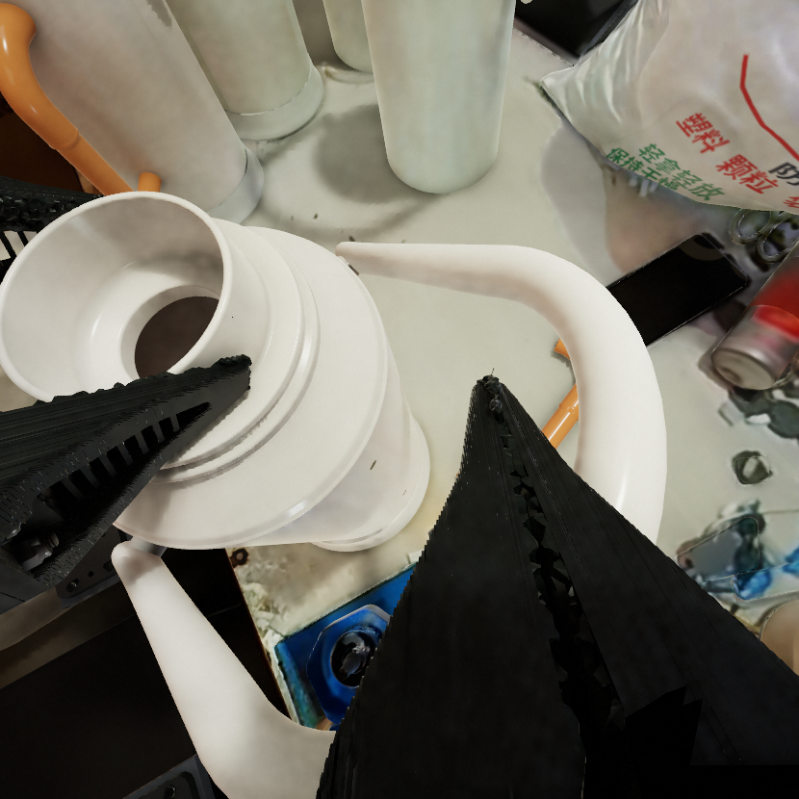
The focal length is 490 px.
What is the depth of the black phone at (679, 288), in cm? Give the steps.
True span ≈ 8.0 cm
Edge pixels: (659, 256), (696, 315)
Span in the image = √((696 - 659)² + (315 - 256)²) = 70 px
Depth = focal length × true span / span in the image = 490 × 8.0 / 70 = 56.0 cm
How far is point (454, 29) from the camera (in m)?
0.420
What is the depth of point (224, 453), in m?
0.164
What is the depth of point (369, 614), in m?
0.301
